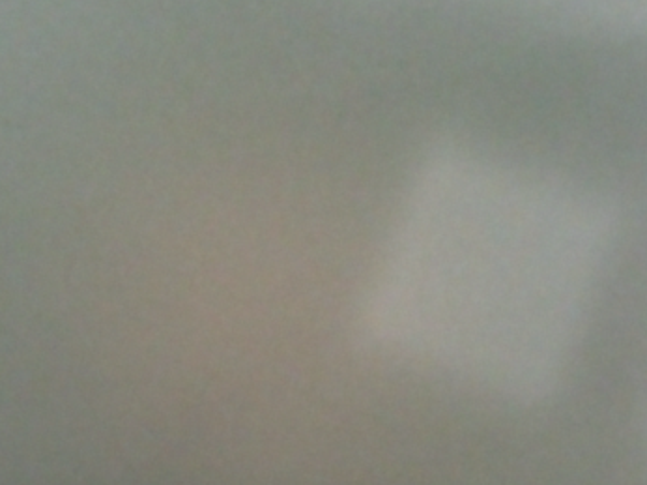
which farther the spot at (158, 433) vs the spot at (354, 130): The spot at (354, 130)
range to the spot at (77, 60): 7.9 inches
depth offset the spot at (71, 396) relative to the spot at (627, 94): -2.5 inches
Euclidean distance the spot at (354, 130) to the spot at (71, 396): 3.0 inches
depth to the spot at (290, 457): 6.0 inches
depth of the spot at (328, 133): 7.8 inches
